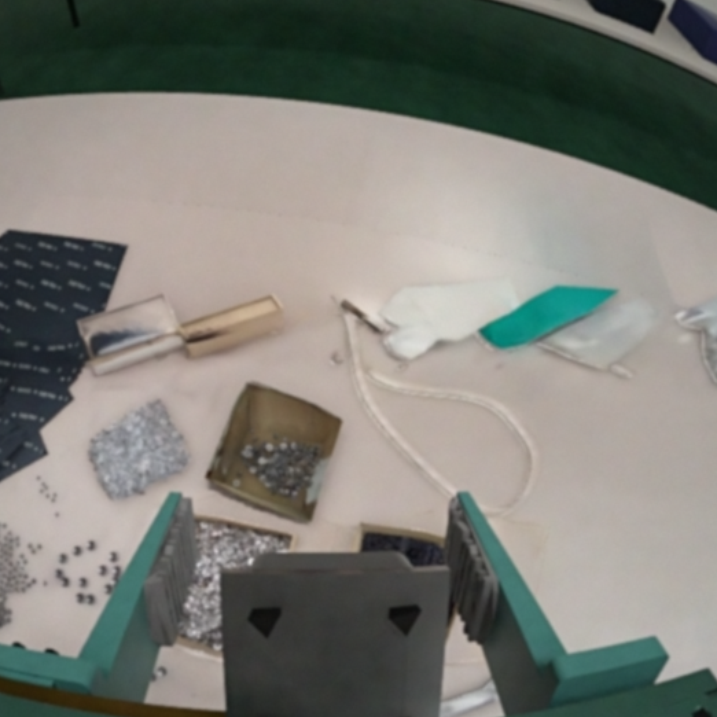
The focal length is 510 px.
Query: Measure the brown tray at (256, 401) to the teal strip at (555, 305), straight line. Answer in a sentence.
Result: Going straight from the brown tray at (256, 401) to the teal strip at (555, 305) covers 20.2 in.
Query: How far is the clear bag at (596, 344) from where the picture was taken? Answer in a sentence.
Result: From the lens, the clear bag at (596, 344) is about 31.4 in away.
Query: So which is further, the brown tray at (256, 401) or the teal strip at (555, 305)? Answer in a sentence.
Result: Between the brown tray at (256, 401) and the teal strip at (555, 305), the more distant from the lens is the teal strip.
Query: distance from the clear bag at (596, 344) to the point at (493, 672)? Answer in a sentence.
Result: The actual distance between the clear bag at (596, 344) and the point at (493, 672) is close to 30.9 in.
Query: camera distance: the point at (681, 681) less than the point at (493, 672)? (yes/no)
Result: yes
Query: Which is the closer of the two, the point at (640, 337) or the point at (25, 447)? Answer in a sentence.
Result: The nearer to the camera, of the point at (640, 337) and the point at (25, 447), is the point at (25, 447).
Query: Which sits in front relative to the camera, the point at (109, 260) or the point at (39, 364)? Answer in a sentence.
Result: The point at (109, 260) and the point at (39, 364) differ in depth, and the closer of them is the point at (39, 364).
